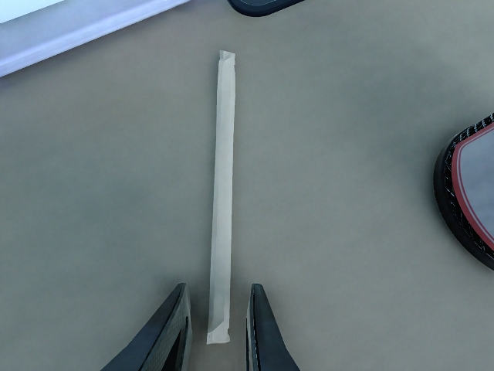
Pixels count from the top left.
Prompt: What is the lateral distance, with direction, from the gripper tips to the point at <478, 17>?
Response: 164 millimetres right

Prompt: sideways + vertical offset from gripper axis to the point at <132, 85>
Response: 55 millimetres left; 69 millimetres up

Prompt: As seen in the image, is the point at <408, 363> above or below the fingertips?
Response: Below

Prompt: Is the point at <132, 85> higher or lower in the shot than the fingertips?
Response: Higher

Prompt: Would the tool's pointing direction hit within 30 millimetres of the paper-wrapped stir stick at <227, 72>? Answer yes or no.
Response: No

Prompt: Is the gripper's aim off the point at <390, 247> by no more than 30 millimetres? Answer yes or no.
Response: No

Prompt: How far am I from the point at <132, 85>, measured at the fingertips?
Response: Around 125 millimetres

